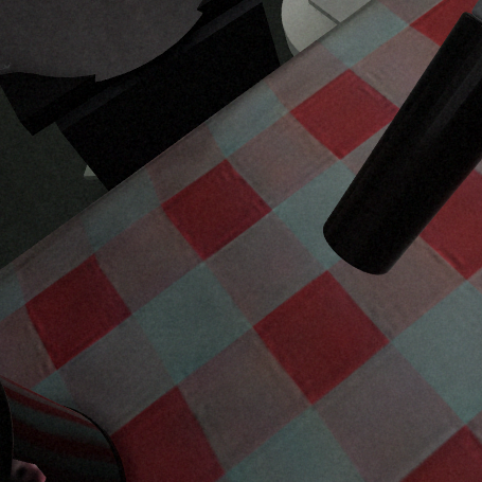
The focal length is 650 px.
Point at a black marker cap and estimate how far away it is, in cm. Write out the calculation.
Position in the image: (392, 199)
Edge pixels: (389, 123), (469, 175)
Apparent span = sqrt((469 - 389)^2 + (175 - 123)^2) = 95 px
Physical span: about 1.5 cm
Depth = focal length * physical span / apparent span = 650 * 1.5 / 95 = 10.3 cm
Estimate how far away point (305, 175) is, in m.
0.314
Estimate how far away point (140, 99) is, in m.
0.388
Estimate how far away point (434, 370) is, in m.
0.252
